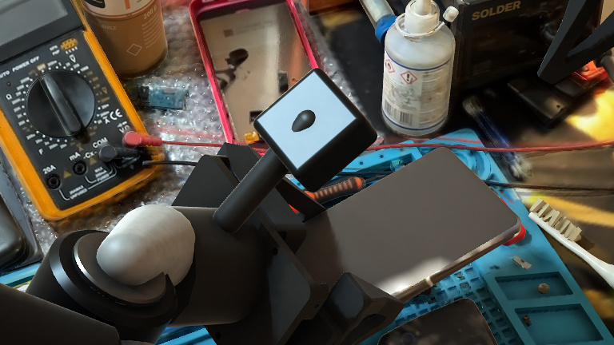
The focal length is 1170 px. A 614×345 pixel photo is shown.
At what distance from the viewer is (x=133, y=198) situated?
78.5cm

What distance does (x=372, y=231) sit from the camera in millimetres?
655

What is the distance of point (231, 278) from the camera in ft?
1.778

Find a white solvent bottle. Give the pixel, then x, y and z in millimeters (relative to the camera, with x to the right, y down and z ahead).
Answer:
[428,100], at (82, -49, 787)

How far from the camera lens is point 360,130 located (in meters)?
0.524

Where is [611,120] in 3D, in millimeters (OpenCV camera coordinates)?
(214, -36, 822)

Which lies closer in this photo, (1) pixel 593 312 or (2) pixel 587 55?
(2) pixel 587 55

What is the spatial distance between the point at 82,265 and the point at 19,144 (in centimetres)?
30.9

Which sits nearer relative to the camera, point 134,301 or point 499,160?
point 134,301

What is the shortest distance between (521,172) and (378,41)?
156 millimetres

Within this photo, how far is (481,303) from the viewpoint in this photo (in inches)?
28.71

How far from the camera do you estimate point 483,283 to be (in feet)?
2.422

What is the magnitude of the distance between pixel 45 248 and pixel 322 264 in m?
0.215

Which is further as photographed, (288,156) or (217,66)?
(217,66)

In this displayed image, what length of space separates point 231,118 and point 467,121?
166 millimetres

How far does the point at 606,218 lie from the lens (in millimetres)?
771

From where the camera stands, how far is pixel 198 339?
0.717 meters

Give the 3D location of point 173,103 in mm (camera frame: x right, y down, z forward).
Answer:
(-95, -49, 831)
